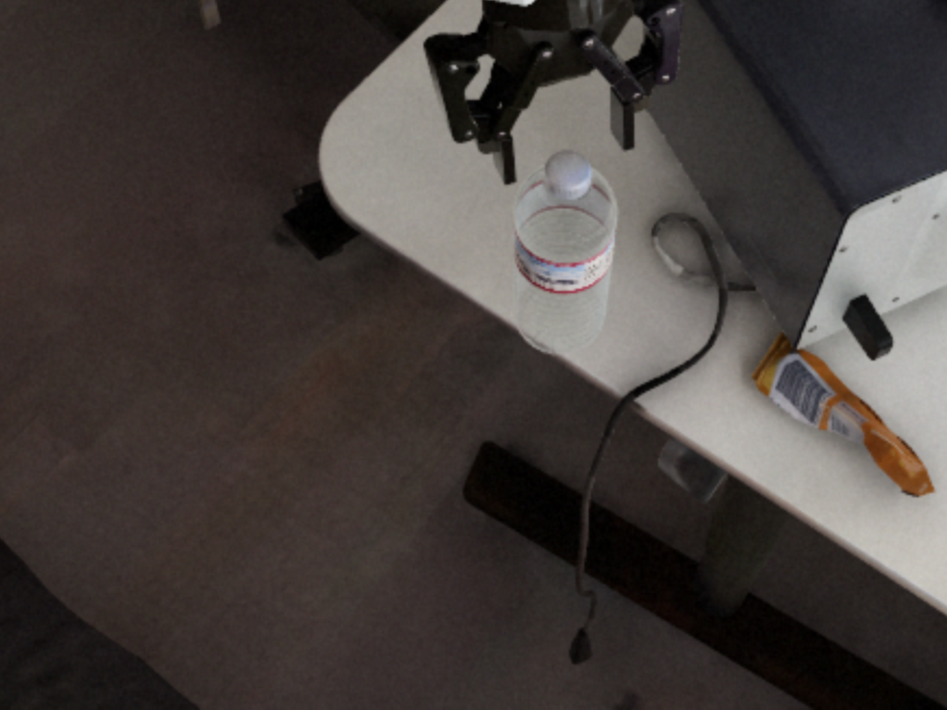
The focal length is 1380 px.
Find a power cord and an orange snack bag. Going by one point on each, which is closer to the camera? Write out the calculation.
Power cord: pixel (583, 648), depth ≈ 141.1 cm
Orange snack bag: pixel (806, 389), depth ≈ 94.5 cm
Depths: 94.5 < 141.1
Answer: orange snack bag
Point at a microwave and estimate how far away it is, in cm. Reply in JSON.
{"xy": [874, 120], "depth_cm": 84.0}
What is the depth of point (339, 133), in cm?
104.4
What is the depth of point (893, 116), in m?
0.843
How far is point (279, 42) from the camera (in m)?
2.014
